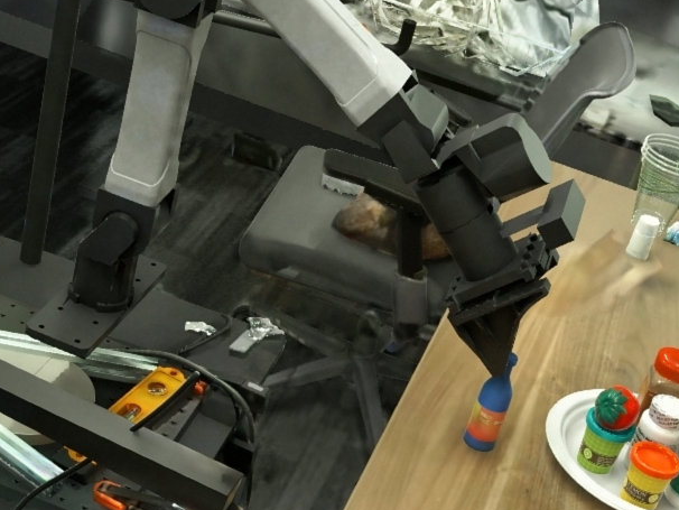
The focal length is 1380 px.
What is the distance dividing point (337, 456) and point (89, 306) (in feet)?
5.58

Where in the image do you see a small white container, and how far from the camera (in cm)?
[643,234], 182.1 cm

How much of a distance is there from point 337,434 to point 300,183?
58.5 centimetres

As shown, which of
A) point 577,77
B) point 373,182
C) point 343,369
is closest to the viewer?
point 373,182

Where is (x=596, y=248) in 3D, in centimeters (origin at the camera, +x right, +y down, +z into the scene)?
(34.2, -0.9, 183.8)

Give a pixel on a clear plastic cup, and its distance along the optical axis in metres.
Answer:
(660, 185), 1.859 metres

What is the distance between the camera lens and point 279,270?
2754 mm

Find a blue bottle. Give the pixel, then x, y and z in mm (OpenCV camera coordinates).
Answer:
(485, 411), at (144, 155, 1367)

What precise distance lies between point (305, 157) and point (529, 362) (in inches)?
63.16

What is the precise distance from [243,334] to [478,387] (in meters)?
0.38

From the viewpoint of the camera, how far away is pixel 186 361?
5.198ft

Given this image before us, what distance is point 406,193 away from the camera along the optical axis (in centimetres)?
259.1

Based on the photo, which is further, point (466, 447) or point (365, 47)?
point (466, 447)

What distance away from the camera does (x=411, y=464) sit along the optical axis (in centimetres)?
134.6

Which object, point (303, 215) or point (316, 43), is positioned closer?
point (316, 43)

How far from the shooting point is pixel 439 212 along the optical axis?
1275mm

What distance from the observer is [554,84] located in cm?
292.9

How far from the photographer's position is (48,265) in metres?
1.79

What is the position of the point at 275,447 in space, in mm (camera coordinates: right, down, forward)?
(-141, 423, 3038)

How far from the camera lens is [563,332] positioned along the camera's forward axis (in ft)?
5.35
